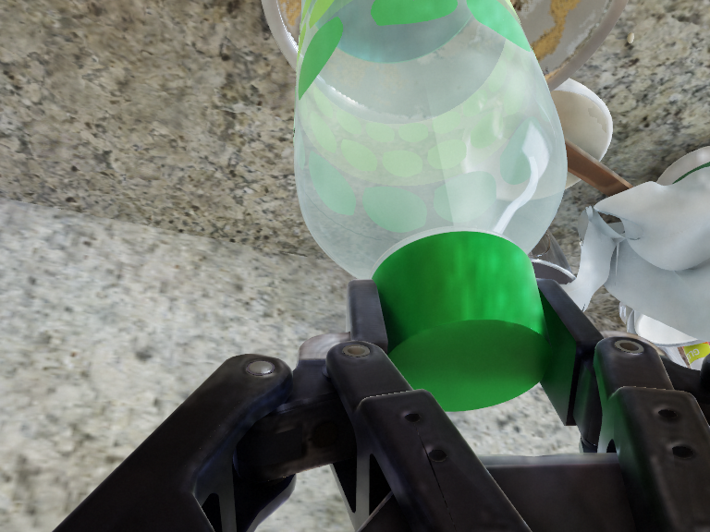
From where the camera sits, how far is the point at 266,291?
68.4cm

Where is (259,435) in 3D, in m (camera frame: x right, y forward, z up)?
(-0.017, 0.114, -0.031)

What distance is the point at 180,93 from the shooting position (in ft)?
1.812

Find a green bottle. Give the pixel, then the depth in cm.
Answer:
(404, 103), 15.9 cm

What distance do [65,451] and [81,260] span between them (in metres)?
0.195

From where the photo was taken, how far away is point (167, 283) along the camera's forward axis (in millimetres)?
646

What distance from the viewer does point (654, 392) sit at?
102 millimetres

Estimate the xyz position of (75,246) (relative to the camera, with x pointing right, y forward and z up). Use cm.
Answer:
(-28.0, 63.3, 2.0)

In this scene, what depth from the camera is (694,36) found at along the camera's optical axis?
0.535 meters

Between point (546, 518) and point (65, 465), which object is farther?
point (65, 465)

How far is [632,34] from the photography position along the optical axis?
0.526 meters

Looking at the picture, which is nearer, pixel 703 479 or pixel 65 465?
pixel 703 479

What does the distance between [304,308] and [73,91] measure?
0.307m

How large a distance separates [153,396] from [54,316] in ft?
0.393

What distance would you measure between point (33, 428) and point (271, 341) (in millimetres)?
227

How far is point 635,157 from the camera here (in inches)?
25.19

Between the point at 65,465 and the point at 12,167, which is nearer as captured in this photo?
the point at 65,465

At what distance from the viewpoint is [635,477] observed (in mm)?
87
